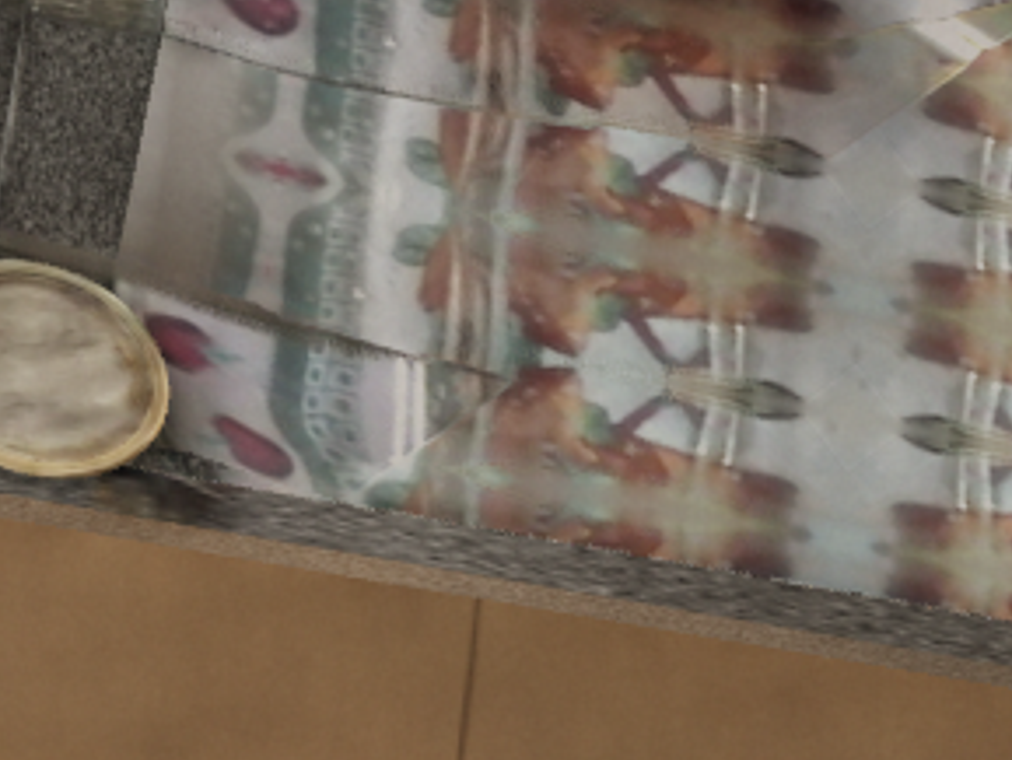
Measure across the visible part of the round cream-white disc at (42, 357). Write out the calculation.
Physical size: about 8.7 cm
Opposite edges: (6, 468), (71, 273)
Size in pixels = sqrt((71 - 6)^2 + (468 - 273)^2) = 206 px
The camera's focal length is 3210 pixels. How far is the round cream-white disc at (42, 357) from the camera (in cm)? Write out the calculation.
Depth = focal length * physical size / size in pixels = 3210 * 8.7 / 206 = 135.6 cm
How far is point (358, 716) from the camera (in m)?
2.199
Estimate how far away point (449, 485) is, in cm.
137.2
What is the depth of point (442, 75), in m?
1.407
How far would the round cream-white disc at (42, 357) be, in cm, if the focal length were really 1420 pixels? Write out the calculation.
Depth = focal length * physical size / size in pixels = 1420 * 8.7 / 206 = 60.0 cm
